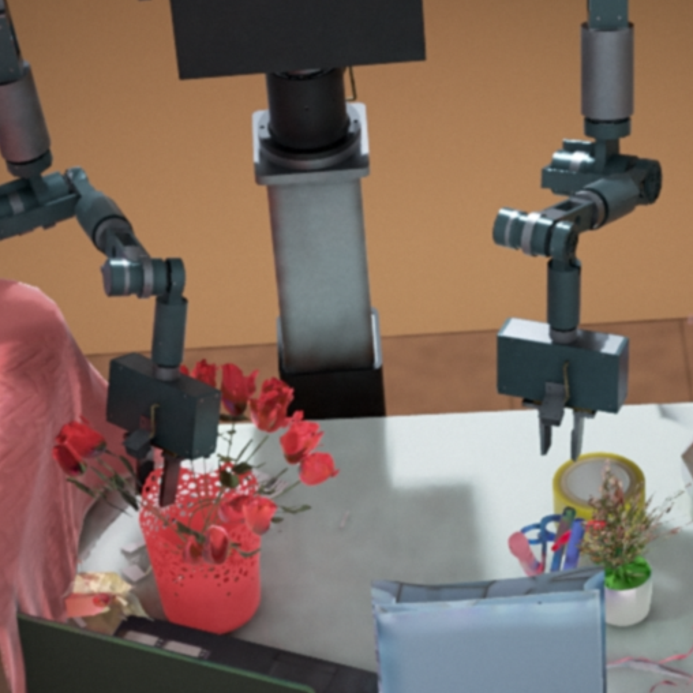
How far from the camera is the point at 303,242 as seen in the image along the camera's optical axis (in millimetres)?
4580

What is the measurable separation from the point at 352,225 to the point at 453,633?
81.6 cm

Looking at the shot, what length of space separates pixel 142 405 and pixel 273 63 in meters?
0.469

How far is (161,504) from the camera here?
430.2 centimetres

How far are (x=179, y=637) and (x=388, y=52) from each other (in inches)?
30.54

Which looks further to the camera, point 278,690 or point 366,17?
point 366,17

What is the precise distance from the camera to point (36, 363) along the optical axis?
14.041 feet

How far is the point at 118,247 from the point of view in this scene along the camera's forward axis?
13.979 ft

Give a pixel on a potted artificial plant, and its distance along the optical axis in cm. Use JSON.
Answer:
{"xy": [625, 609], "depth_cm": 426.9}

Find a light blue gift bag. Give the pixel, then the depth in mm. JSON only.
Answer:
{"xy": [463, 682], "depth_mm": 3965}

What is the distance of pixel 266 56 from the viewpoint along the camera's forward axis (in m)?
4.376

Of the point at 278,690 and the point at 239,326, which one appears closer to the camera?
the point at 278,690

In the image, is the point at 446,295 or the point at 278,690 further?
the point at 446,295

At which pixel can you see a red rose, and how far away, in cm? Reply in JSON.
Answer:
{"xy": [303, 438], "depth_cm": 422.7}

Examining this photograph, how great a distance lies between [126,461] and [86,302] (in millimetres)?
1931

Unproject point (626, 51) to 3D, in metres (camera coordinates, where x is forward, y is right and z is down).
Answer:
(4.320, 0.346, -0.365)

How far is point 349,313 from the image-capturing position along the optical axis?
4.656 m

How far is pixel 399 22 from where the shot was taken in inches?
171.34

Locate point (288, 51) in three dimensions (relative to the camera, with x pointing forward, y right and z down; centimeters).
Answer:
(437.2, -7.3, -36.9)

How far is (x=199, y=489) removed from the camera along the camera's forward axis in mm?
4353
